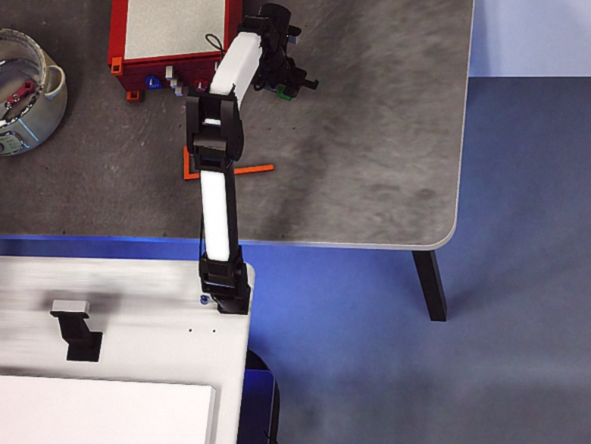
The depth of the surface at <409, 11> is 7.8 feet.
The depth of the surface at <200, 398> is 7.0 feet.
In the real scene, the beige pot located at <10, 142> and the surface at <17, 180> are separated by 0.3 feet, point to point.
